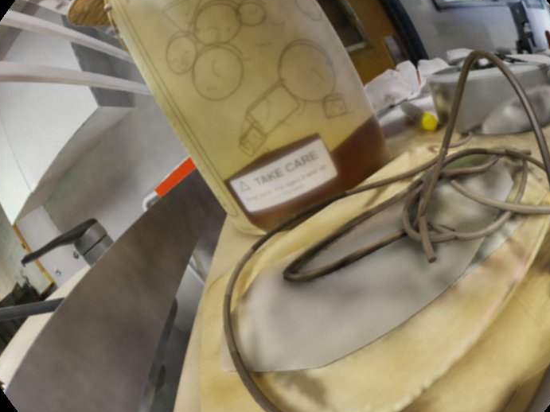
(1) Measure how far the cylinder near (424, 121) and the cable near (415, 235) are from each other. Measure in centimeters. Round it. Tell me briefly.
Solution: About 16 centimetres.
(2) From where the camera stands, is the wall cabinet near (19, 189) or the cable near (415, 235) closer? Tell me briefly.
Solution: The cable, I think.
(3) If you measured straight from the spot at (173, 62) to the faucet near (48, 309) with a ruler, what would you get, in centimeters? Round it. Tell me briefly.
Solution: Around 25 centimetres.
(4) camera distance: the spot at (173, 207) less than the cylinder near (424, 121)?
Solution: No
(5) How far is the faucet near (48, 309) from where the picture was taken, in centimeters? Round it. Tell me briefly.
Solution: It's 13 centimetres away.
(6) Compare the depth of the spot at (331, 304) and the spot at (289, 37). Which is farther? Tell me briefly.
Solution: That would be the spot at (289, 37).
